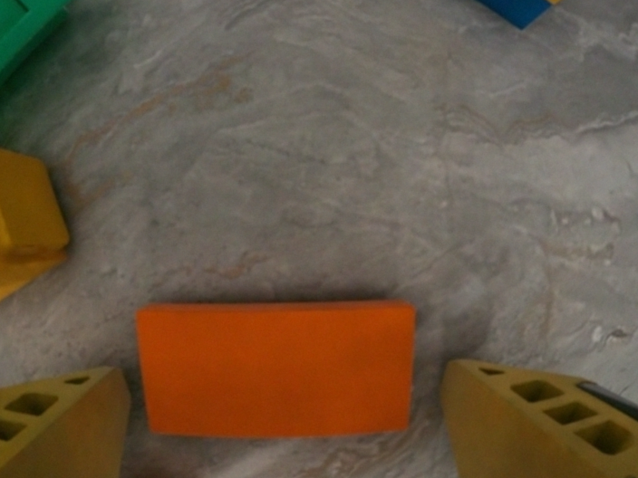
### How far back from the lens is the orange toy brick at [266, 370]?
Relative to the camera, the orange toy brick at [266, 370] sits at a depth of 8.1 centimeters.

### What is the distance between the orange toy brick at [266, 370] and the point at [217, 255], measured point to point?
The distance separating the orange toy brick at [266, 370] and the point at [217, 255] is roughly 3.2 centimeters.

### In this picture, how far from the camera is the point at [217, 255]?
Looking through the camera, the point at [217, 255] is about 9.5 centimeters away.

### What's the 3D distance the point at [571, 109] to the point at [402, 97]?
The distance from the point at [571, 109] to the point at [402, 97] is 6.1 centimeters.

